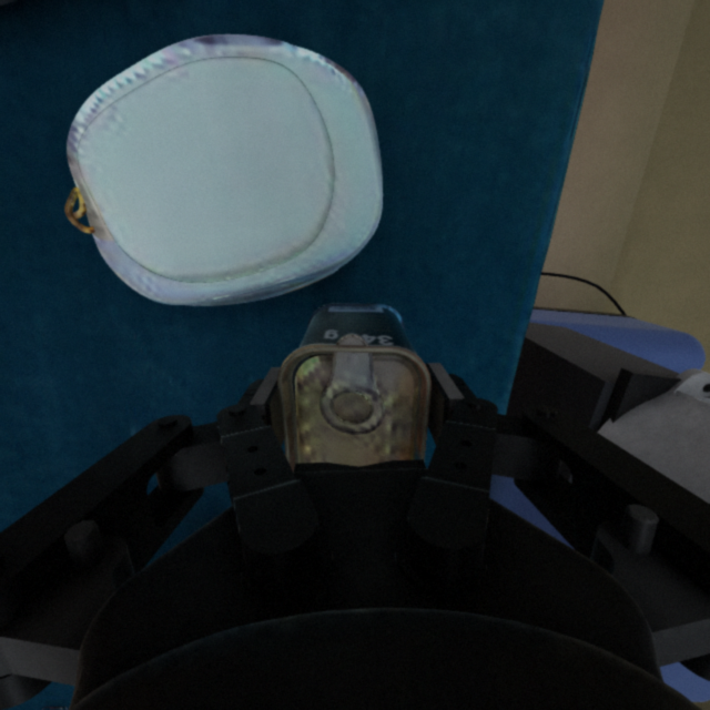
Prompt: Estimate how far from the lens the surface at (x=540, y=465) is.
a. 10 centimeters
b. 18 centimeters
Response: a.

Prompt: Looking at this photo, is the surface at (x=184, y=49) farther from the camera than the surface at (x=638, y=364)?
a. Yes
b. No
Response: b.

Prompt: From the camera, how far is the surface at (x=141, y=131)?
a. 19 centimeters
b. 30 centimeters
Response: a.

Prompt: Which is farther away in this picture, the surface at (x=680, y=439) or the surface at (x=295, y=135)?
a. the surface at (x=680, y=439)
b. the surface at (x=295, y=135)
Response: a.

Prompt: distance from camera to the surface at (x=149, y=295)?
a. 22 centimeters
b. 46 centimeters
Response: a.

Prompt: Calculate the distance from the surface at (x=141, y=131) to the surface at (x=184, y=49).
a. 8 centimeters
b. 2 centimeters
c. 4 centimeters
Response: c.

